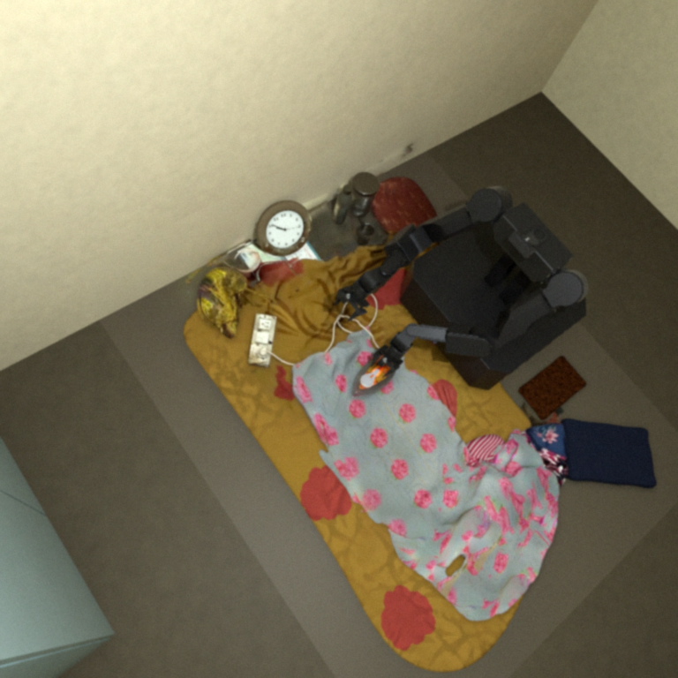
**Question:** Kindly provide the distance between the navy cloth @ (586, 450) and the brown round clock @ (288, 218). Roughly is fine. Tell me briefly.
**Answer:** Just about 1.6 meters.

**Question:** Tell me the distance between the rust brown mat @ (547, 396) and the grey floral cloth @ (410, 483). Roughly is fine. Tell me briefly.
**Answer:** Straight line: 0.8 meters.

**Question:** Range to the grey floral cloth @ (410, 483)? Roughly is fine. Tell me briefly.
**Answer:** Close to 2.4 meters.

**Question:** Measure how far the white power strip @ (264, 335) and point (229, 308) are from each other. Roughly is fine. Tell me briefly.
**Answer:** Straight line: 0.2 meters.

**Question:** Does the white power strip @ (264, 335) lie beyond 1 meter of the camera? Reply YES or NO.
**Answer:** YES

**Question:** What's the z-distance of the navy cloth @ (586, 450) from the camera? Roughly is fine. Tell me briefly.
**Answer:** Depth: 2.5 meters.

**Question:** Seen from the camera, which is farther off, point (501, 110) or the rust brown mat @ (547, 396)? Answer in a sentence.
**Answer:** I think point (501, 110).

